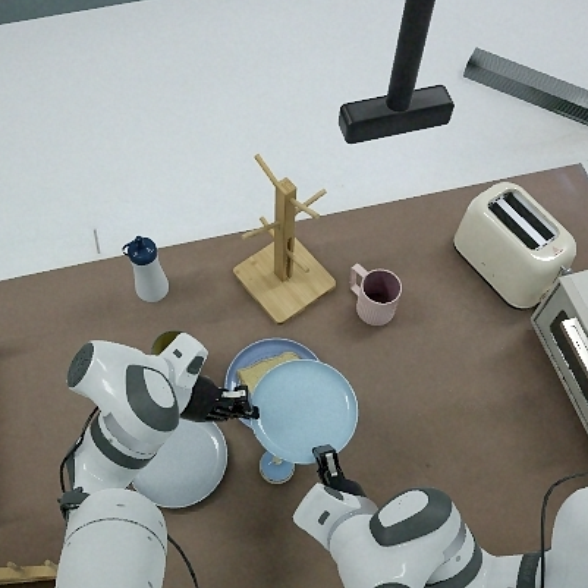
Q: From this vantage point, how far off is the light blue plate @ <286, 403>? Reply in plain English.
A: The light blue plate @ <286, 403> has a depth from the camera of 1.30 m.
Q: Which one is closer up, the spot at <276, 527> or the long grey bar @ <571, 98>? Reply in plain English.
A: Of the spot at <276, 527> and the long grey bar @ <571, 98>, the camera is closer to the spot at <276, 527>.
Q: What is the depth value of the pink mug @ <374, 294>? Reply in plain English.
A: Looking through the camera, the pink mug @ <374, 294> is about 1.58 m away.
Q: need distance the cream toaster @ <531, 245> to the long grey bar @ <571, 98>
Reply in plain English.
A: distance from the cream toaster @ <531, 245> to the long grey bar @ <571, 98> is roughly 0.52 m
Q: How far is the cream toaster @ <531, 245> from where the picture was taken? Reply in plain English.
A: In camera coordinates, the cream toaster @ <531, 245> has a depth of 1.51 m.
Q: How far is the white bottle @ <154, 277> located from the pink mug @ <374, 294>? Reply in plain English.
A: The pink mug @ <374, 294> lies at a distance from the white bottle @ <154, 277> of about 0.46 m.
